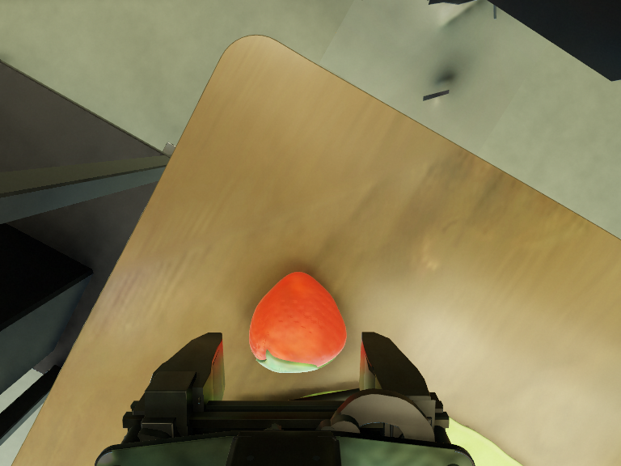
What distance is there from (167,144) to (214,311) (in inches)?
26.32

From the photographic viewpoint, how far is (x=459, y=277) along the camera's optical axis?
0.243 metres

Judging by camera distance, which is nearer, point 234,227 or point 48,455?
point 234,227

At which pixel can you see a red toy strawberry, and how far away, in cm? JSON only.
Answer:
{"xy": [309, 319], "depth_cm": 21.3}

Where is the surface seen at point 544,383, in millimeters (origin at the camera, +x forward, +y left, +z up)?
(254, -121, -78)

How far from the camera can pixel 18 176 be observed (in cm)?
37.7

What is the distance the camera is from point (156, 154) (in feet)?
2.601

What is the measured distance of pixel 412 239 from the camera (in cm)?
23.9

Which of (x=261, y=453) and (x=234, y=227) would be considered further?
(x=234, y=227)

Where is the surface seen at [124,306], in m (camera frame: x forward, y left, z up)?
(0.243, 0.093, -0.036)

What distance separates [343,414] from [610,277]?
7.04 inches

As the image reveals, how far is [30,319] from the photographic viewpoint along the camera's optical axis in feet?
2.124

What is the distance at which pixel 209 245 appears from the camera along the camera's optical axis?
0.781 feet

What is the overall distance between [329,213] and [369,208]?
0.020 metres

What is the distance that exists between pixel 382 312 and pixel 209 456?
13.3 cm

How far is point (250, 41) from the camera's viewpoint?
0.725 feet

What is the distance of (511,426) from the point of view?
0.258m

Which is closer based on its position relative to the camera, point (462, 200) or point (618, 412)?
point (462, 200)
